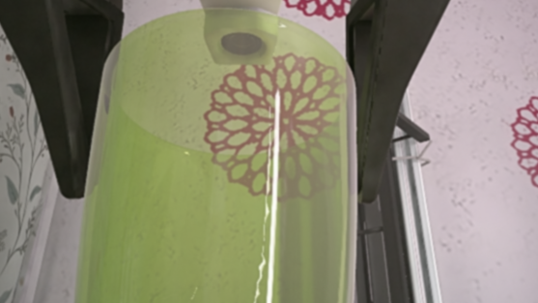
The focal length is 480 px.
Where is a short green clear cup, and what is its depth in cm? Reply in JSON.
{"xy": [237, 166], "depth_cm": 10.6}
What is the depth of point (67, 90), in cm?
13.1
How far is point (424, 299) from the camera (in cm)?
48.4
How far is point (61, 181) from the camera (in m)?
0.14
